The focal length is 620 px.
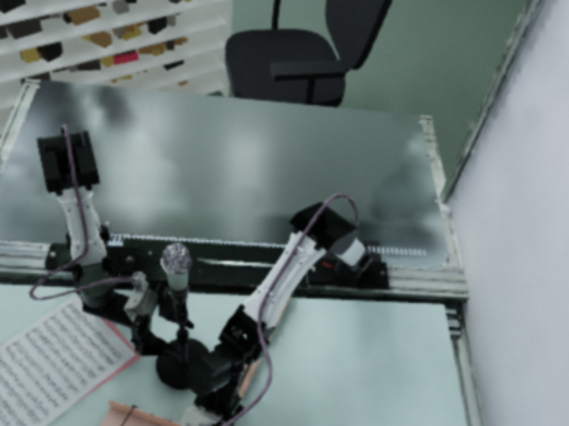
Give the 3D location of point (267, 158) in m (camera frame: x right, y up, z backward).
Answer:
(-0.046, 0.156, -1.764)

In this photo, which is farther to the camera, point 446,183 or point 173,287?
point 446,183

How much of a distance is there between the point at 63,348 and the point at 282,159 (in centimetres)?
76.5

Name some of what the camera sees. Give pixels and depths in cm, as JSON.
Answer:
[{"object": "white sheet music", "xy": [48, 363], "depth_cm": 132.5}]

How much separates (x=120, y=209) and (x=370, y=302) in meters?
0.667

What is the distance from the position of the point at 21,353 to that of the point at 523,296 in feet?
3.456

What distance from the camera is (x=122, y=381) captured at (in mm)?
1318

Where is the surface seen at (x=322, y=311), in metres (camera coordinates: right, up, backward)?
(0.090, -0.233, -1.471)

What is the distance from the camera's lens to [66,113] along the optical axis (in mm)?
1791

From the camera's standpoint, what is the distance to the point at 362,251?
1.379 metres

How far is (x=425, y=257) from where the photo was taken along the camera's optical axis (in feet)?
5.232

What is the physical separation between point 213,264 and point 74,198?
448 millimetres

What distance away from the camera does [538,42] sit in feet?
4.212

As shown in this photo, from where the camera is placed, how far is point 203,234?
156.6cm

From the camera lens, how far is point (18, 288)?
1.431 meters

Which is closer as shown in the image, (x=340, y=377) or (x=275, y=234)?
(x=340, y=377)

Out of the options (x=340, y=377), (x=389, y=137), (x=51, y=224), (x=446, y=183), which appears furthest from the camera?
(x=389, y=137)

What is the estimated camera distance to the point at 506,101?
1414 millimetres
